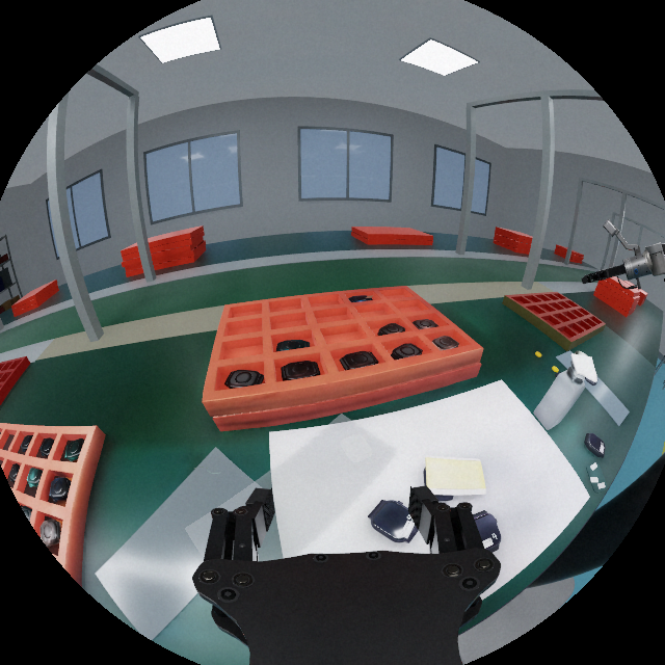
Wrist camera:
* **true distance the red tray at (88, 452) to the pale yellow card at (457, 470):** 52.5 cm
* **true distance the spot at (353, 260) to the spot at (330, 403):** 82.1 cm
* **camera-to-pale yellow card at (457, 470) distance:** 24.1 cm
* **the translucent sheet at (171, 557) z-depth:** 14.7 cm
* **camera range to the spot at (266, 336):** 41.0 cm
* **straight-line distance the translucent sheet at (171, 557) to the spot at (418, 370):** 41.8 cm
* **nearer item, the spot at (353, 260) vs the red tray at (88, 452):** The red tray at (88, 452)
